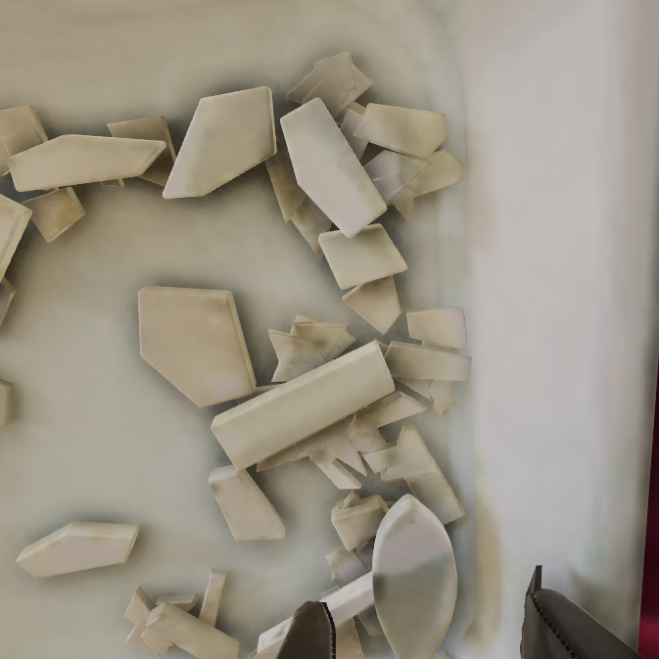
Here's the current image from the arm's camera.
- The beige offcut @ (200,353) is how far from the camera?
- The camera is 8.9 centimetres from the beige offcut @ (200,353).
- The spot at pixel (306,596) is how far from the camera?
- The camera is 10.8 centimetres from the spot at pixel (306,596).
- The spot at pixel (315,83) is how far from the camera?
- The camera is 7.9 centimetres from the spot at pixel (315,83).
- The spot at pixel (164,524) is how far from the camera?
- The camera is 10.4 centimetres from the spot at pixel (164,524).
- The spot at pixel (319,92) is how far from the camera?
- The camera is 7.9 centimetres from the spot at pixel (319,92).
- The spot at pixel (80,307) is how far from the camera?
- The camera is 9.1 centimetres from the spot at pixel (80,307).
